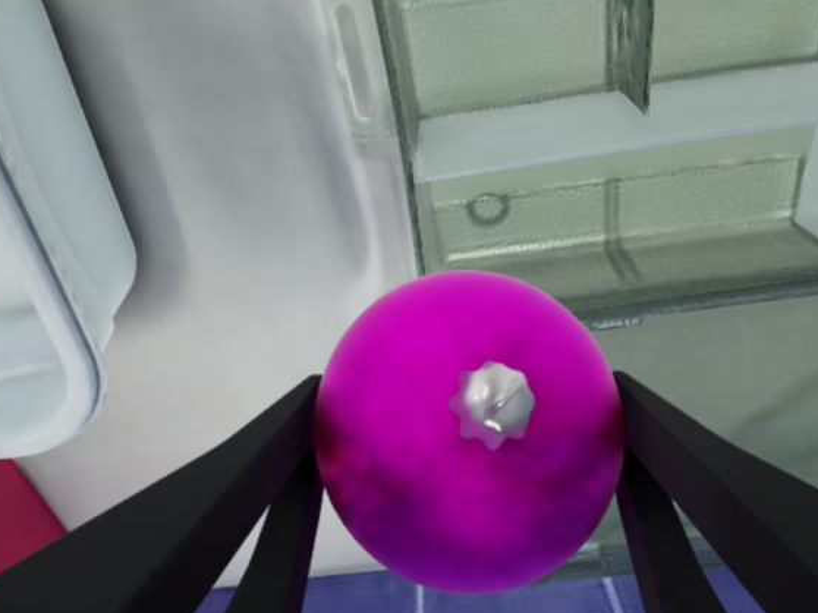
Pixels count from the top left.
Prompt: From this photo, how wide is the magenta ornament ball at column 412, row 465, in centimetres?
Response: Probably around 5.2 centimetres.

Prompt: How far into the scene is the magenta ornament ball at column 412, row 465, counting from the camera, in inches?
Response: I'd estimate 3.3 inches.

